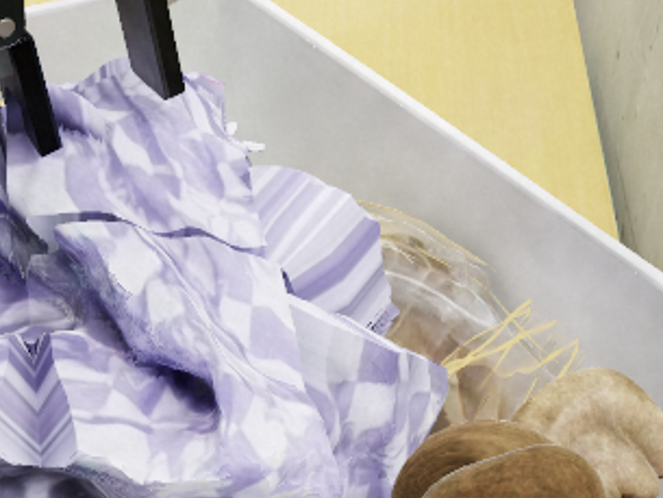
The picture puts pixel (331, 61) at a depth of 597 mm.
The picture puts pixel (485, 201) at a depth of 541 mm.
The z-distance from the camera to pixel (194, 486) is 353 mm.
The distance from the camera to pixel (598, 303) comes out to 506 mm.
Pixel (105, 312) is at a depth of 392 mm.
